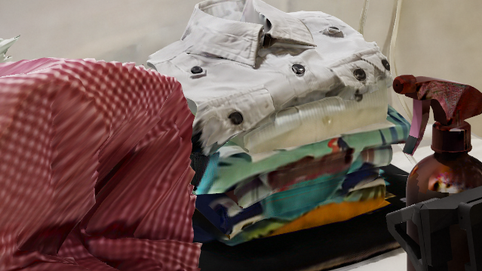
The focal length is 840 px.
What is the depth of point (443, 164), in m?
0.670
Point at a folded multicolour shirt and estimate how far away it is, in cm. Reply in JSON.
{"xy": [356, 164], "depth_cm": 82.7}
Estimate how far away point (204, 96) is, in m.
0.786
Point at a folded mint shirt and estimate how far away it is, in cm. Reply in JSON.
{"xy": [213, 173], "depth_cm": 77.5}
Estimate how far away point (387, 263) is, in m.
0.804
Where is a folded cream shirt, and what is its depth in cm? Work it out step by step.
Pixel: (307, 129)
Edges: (305, 103), (318, 141)
Span in pixels = sqrt((318 - 305)^2 + (141 - 103)^2) = 40 px
Physical span: about 3.9 cm
Distance = focal length * physical span / span in pixels = 840 * 3.9 / 40 = 81.9 cm
